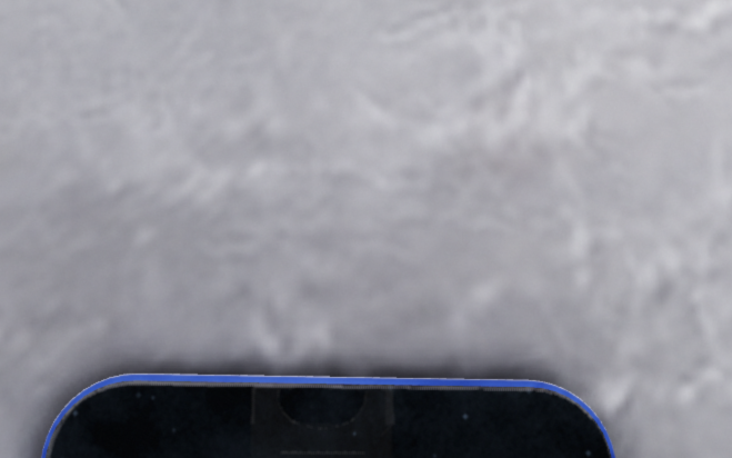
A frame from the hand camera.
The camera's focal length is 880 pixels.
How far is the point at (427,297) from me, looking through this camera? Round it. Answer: 12 centimetres.
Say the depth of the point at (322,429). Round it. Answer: 11 centimetres.
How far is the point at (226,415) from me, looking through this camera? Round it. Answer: 11 centimetres.
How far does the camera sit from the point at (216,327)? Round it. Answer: 12 centimetres.
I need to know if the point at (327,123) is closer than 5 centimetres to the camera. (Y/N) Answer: N.
